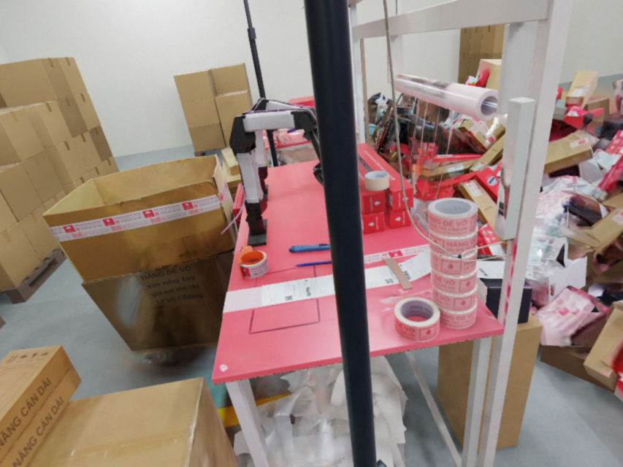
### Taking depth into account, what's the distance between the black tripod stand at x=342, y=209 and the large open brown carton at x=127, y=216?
approximately 1.56 m

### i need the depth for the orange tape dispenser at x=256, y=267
approximately 1.18 m

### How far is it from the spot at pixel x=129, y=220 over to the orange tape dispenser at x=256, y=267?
approximately 0.84 m

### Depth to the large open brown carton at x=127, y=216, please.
approximately 1.65 m

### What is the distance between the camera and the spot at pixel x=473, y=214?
approximately 0.76 m

